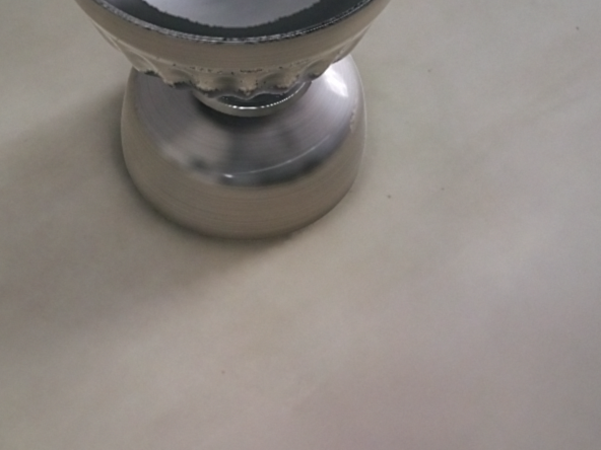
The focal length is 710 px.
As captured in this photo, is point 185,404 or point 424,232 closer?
point 185,404

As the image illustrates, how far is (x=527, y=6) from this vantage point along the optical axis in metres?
0.480

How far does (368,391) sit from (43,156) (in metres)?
0.218

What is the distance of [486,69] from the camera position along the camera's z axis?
451 mm

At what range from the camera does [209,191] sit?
0.349 m

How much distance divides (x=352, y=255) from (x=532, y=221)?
10.5 centimetres

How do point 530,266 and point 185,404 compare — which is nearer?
point 185,404

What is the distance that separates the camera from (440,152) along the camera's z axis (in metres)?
0.418

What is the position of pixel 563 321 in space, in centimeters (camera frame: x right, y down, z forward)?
(13.7, 5.1, 37.4)

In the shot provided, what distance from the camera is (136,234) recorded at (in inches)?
14.77

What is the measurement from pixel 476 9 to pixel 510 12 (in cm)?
2.2

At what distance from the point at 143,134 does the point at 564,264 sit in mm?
234

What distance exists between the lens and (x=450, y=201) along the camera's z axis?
1.322 feet

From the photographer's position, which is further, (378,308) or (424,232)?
(424,232)

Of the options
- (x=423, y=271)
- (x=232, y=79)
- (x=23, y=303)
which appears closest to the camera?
(x=232, y=79)

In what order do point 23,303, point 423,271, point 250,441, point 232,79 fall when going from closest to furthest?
point 232,79
point 250,441
point 23,303
point 423,271

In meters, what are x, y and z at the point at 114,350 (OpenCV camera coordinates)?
(-0.091, 0.061, 0.344)

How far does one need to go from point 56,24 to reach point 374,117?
0.202 m

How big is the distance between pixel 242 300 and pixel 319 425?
0.074 metres

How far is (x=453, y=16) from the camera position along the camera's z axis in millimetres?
470

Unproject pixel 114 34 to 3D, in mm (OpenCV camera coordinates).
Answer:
(-65, -66, 248)

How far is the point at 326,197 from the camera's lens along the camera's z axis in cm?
37.5

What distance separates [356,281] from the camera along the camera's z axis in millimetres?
374
